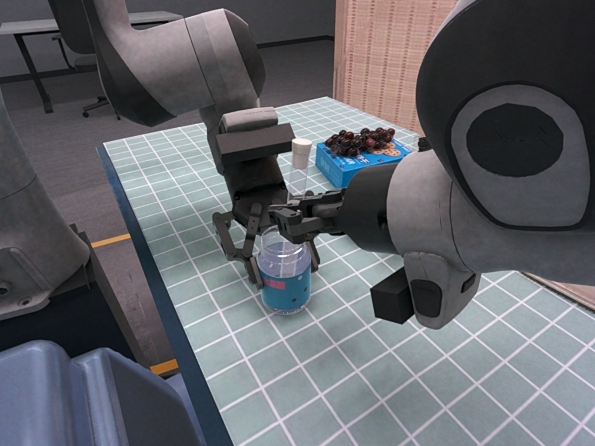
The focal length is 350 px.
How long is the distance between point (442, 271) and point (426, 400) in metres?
0.192

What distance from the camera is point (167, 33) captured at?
1.225 feet

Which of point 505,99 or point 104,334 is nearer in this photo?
point 505,99

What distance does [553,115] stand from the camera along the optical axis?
118mm

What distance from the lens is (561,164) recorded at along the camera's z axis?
12.7 cm

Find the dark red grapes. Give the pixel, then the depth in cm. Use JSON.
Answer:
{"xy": [350, 147], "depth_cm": 68.2}

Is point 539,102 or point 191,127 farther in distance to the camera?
point 191,127

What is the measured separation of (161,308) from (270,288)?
0.157m

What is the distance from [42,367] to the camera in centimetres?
36.2

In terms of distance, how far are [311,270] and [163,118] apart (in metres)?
0.256

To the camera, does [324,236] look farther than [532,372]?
Yes

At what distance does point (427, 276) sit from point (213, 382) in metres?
0.258

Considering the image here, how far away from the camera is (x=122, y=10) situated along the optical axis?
373 mm

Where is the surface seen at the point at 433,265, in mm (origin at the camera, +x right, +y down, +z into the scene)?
(91, 28, 234)

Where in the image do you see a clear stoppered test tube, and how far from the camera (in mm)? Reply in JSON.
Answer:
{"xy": [297, 178], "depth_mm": 367}

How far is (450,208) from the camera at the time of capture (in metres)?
0.211

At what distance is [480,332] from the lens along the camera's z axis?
0.416 metres

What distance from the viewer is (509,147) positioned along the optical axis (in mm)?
135

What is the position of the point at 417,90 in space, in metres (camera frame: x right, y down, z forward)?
(0.055, -0.060, 0.160)
